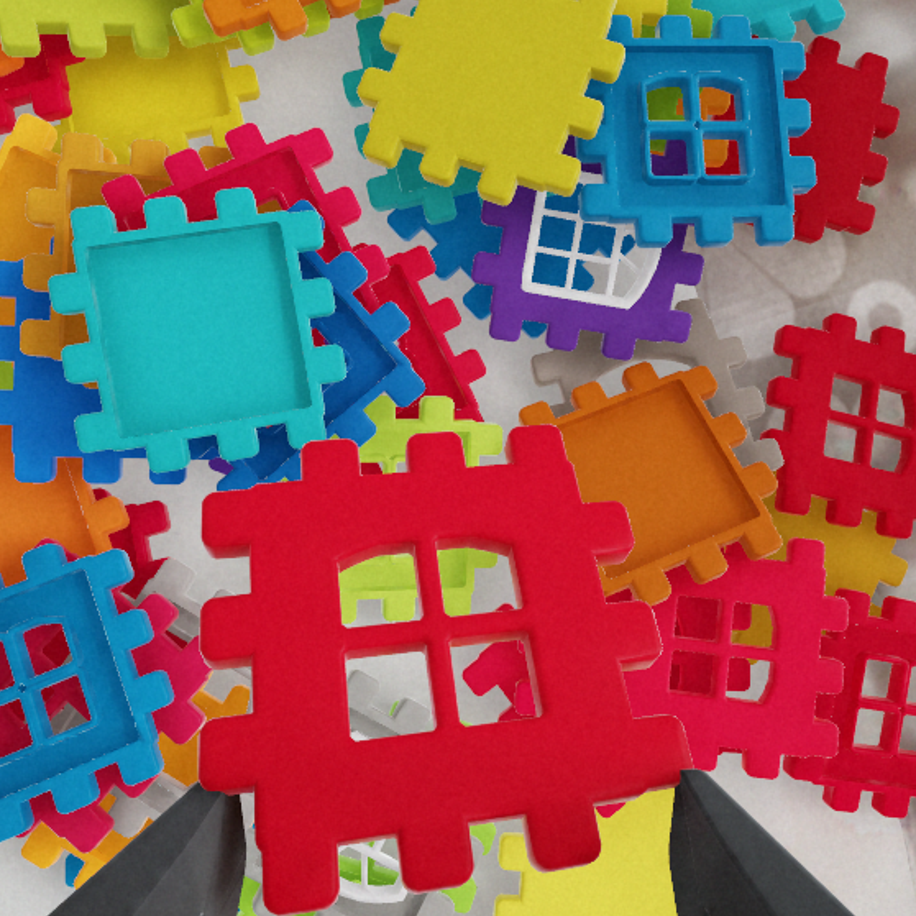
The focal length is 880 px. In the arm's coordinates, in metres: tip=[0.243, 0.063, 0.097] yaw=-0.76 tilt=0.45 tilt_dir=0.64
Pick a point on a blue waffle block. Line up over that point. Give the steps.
Blue waffle block: pixel (714, 197)
Spot straight below the gripper: (426, 631)
Error right in the picture ≈ 0.066 m
Error up in the picture ≈ 0.104 m
Picture right, in the arm's axes = (cos(yaw), sin(yaw)) = (cos(-0.76), sin(-0.76)) = (0.725, -0.689)
Picture up, in the arm's axes = (-sin(yaw), cos(yaw)) = (0.689, 0.725)
Move = error right × picture right + error up × picture up = 0.066 × (0.725, -0.689) + 0.104 × (0.689, 0.725) = (0.120, 0.030) m
New position = tip + move = (0.243, 0.063) + (0.120, 0.030) = (0.363, 0.093) m
Length of the move = √(0.120² + 0.030²) = 0.124 m
Lined up before the move (within 0.02 m)? 0.124 ≥ 0.02, so no
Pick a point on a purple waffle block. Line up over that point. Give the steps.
Purple waffle block: pixel (599, 314)
Spot straight below the gripper: (426, 631)
Error right in the picture ≈ 0.042 m
Error up in the picture ≈ 0.079 m
Picture right, in the arm's axes = (cos(yaw), sin(yaw)) = (cos(-0.76), sin(-0.76)) = (0.725, -0.689)
Picture up, in the arm's axes = (-sin(yaw), cos(yaw)) = (0.689, 0.725)
Move = error right × picture right + error up × picture up = 0.042 × (0.725, -0.689) + 0.079 × (0.689, 0.725) = (0.085, 0.028) m
New position = tip + move = (0.243, 0.063) + (0.085, 0.028) = (0.328, 0.091) m
Length of the move = √(0.085² + 0.028²) = 0.089 m
Lined up before the move (within 0.02 m)? 0.089 ≥ 0.02, so no
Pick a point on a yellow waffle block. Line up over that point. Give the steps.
Yellow waffle block: pixel (514, 45)
Spot straight below the gripper: (426, 631)
Error right in the picture ≈ 0.018 m
Error up in the picture ≈ 0.137 m
Picture right, in the arm's axes = (cos(yaw), sin(yaw)) = (cos(-0.76), sin(-0.76)) = (0.725, -0.689)
Picture up, in the arm's axes = (-sin(yaw), cos(yaw)) = (0.689, 0.725)
Move = error right × picture right + error up × picture up = 0.018 × (0.725, -0.689) + 0.137 × (0.689, 0.725) = (0.107, 0.087) m
New position = tip + move = (0.243, 0.063) + (0.107, 0.087) = (0.350, 0.150) m
Length of the move = √(0.107² + 0.087²) = 0.138 m
Lined up before the move (within 0.02 m)? 0.138 ≥ 0.02, so no
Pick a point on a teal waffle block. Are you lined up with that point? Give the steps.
Teal waffle block: pixel (238, 289)
Spot straight below the gripper: (426, 631)
Error right in the picture ≈ -0.041 m
Error up in the picture ≈ 0.078 m
Picture right, in the arm's axes = (cos(yaw), sin(yaw)) = (cos(-0.76), sin(-0.76)) = (0.725, -0.689)
Picture up, in the arm's axes = (-sin(yaw), cos(yaw)) = (0.689, 0.725)
Move = error right × picture right + error up × picture up = -0.041 × (0.725, -0.689) + 0.078 × (0.689, 0.725) = (0.024, 0.085) m
New position = tip + move = (0.243, 0.063) + (0.024, 0.085) = (0.267, 0.148) m
Length of the move = √(0.024² + 0.085²) = 0.088 m
Lined up (within 0.02 m)? 0.088 ≥ 0.02, so no
